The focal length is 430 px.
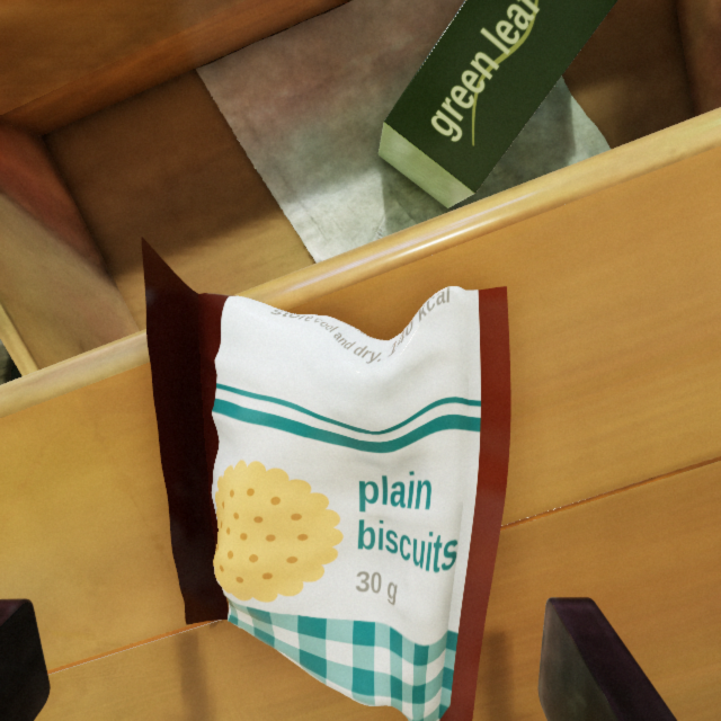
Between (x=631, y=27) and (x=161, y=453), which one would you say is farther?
(x=631, y=27)

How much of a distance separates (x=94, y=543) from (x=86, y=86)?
1.004 ft

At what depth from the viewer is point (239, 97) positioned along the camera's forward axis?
1.038 feet

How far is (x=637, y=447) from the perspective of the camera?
11.7 centimetres

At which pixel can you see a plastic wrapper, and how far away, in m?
(355, 462), 0.090 m

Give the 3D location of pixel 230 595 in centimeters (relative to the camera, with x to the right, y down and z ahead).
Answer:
(-3.1, 5.6, 10.2)

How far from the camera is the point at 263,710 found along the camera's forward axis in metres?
0.139

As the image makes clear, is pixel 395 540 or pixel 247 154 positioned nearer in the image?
pixel 395 540

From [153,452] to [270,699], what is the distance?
0.090 m

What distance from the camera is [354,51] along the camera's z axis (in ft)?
1.016

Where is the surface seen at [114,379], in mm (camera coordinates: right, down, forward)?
(-65, 5, 113)

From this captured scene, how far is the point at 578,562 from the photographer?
0.126m

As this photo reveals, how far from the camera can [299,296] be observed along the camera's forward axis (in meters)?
0.109

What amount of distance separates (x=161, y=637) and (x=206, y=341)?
99mm

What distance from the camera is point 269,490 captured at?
0.091 metres

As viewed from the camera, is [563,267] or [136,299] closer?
[563,267]

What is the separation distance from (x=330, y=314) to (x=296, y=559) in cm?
5.8

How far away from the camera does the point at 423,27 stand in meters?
0.306
